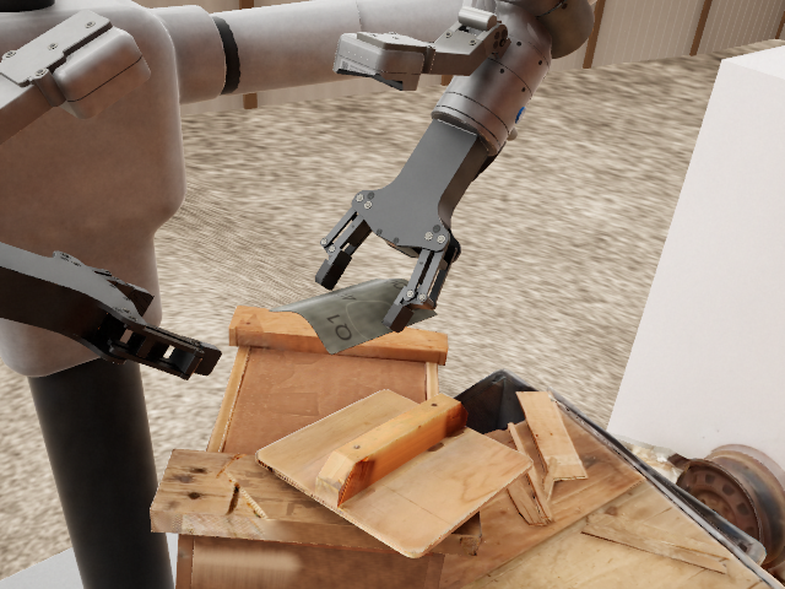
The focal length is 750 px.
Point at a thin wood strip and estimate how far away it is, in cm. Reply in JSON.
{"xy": [613, 531], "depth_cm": 78.2}
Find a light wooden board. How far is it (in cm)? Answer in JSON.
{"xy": [421, 469], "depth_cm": 52.9}
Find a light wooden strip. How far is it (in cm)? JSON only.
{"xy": [555, 444], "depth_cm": 88.5}
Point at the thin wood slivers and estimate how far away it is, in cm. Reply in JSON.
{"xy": [530, 518], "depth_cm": 79.1}
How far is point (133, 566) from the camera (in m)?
1.07
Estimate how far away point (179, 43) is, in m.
0.76
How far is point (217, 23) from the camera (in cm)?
80.1
